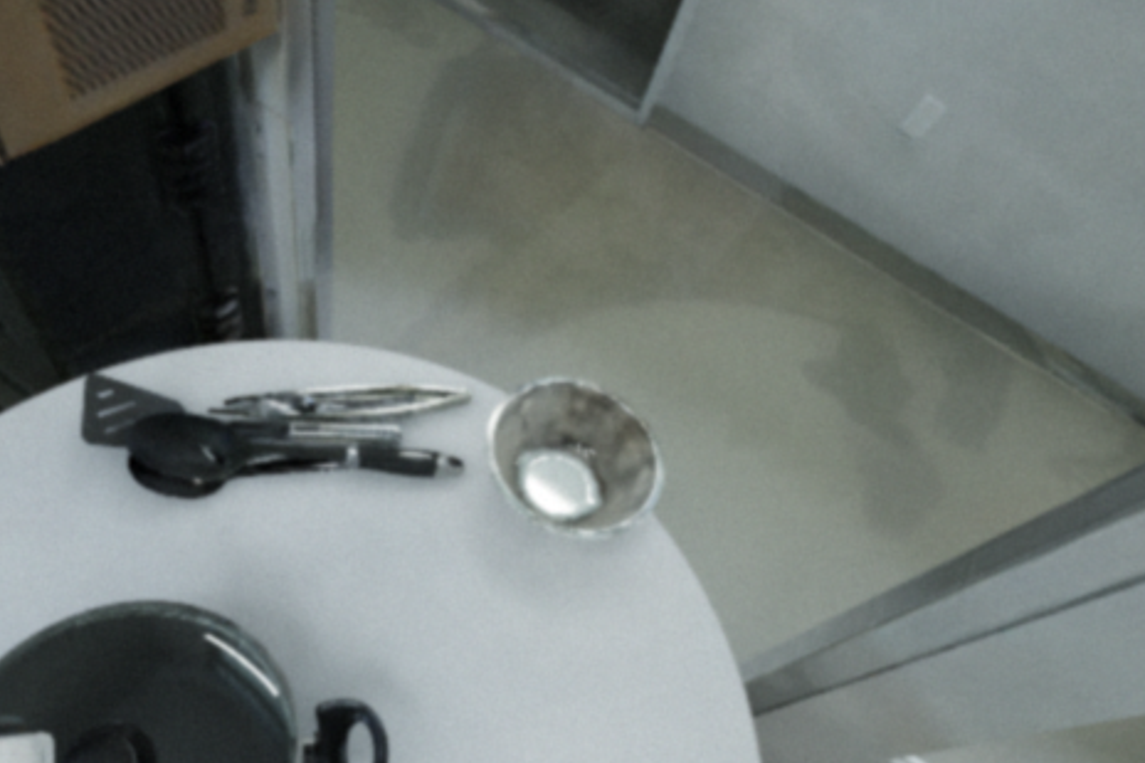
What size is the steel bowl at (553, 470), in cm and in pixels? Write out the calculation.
True size ~ 19.8 cm
Edges: (486, 458), (663, 458)
Apparent size = 663 - 486 = 177 px
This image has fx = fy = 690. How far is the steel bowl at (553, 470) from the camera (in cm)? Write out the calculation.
Depth = focal length * true size / apparent size = 690 * 19.8 / 177 = 77.2 cm
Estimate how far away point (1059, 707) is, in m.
0.850
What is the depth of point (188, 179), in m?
0.892
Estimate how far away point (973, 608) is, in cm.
82.5
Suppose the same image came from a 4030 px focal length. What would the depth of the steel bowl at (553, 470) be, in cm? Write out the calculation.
Depth = focal length * true size / apparent size = 4030 * 19.8 / 177 = 450.8 cm
